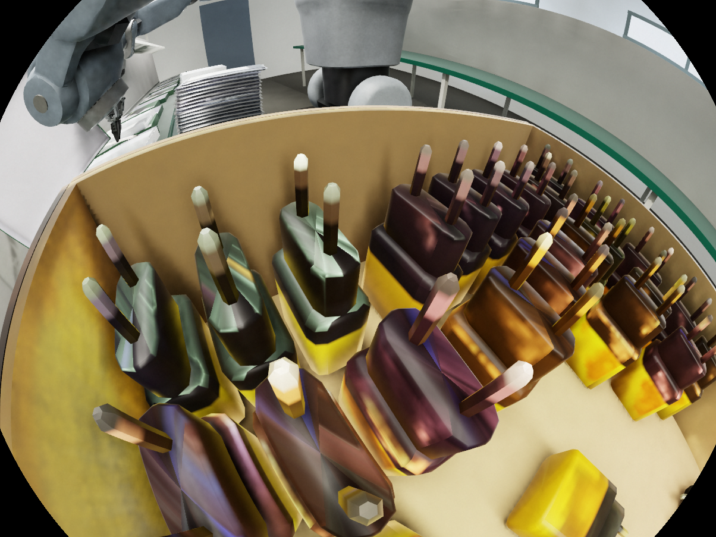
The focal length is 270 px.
**Which is further into the scene, point (285, 330) or the standing charger at (435, 393)?**
point (285, 330)

**Which is further into the scene, point (254, 123) or point (477, 266)?**
point (477, 266)

**Which is further into the scene, point (439, 122) or point (225, 235)?**
point (439, 122)

**please estimate depth for point (426, 228)
Report lengths in cm. A rough figure will do. Leave out the unit.**
8

